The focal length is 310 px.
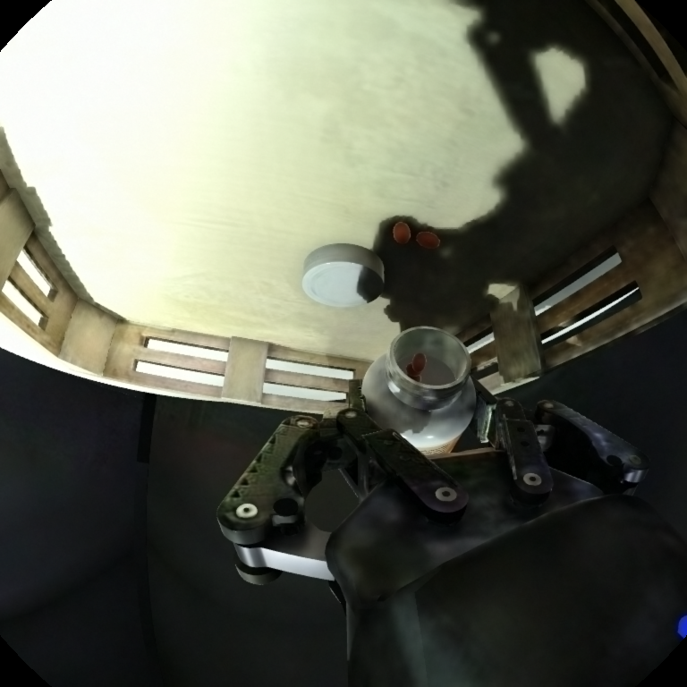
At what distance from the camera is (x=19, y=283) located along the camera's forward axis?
101 mm

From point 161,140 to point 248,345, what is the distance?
170 millimetres

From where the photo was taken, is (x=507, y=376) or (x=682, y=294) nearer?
(x=682, y=294)

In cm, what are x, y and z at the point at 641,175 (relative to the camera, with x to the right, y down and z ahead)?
(11.9, -6.7, 6.9)

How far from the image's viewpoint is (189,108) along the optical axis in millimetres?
69

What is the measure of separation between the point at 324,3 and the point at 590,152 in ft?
0.32

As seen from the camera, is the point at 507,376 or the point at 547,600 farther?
the point at 507,376

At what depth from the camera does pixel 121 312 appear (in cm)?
19.6

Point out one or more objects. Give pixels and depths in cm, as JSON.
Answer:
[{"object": "lid", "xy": [324, 267], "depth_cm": 13.3}]

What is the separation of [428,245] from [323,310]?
0.284 ft

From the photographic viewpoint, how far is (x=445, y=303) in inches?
6.93

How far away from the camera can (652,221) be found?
7.6cm

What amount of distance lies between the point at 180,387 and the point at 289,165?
17.9 cm

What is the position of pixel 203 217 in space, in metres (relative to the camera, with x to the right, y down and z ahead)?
(-0.060, -0.054, 0.116)

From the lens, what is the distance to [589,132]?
0.06m

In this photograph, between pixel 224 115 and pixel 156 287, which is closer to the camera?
pixel 224 115

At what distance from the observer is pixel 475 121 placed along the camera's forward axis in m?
0.07

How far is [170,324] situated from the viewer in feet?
0.70
